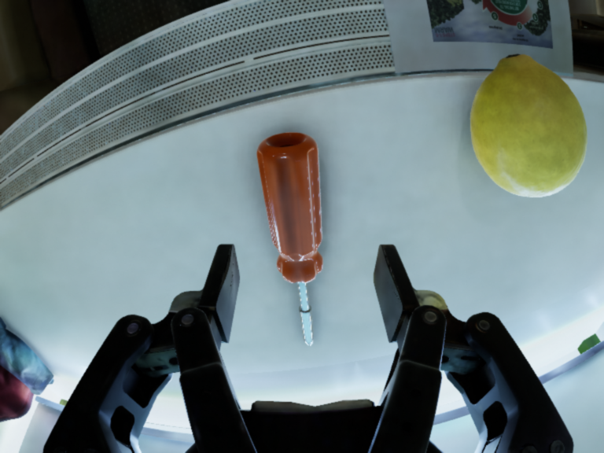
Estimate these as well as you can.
Question: How much more distant from the viewpoint is the blue red cloth at (27, 372) than the yellow lemon at (545, 150) (inches)? A rough figure will do.
Answer: 8 inches.

Question: What distance separates the red screwdriver at (293, 174) from the camera (inches)? A rough figure will do.
Answer: 5 inches.

Question: How far off is the spot at pixel (570, 388) from whoever took this picture (inches)? A rough figure will do.
Answer: 9 inches.

Question: Quick one: depth of the spot at pixel (117, 137) (inches)? A rough figure will do.
Answer: 12 inches.

